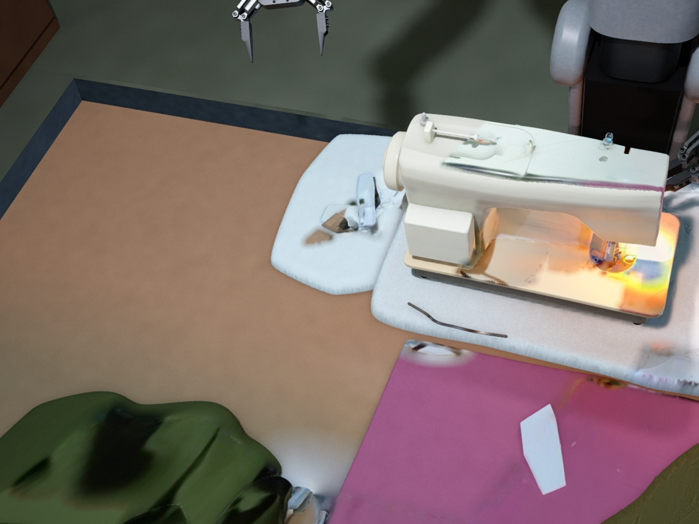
Tell me the distance from the viewpoint to the small brown offcut at x=341, y=224. Use cm. Leave out the unit.

137

Pick the farther one: the spot at x=676, y=156 or the spot at x=455, y=280.

spot at x=676, y=156

What depth would a depth sensor at the camera report for the spot at x=440, y=181? Use cm. Leave out the unit.

108

How far from the camera would you say the spot at x=314, y=204 is? Use cm. Leave out the unit.

142

More than 200 centimetres between the camera and the spot at x=523, y=150? (Y/N)

N

Camera distance of the spot at x=570, y=176? Use cm. Leave out the unit.

102

From the camera, how far is the spot at x=572, y=307? Use cm. Leave out the unit.

120

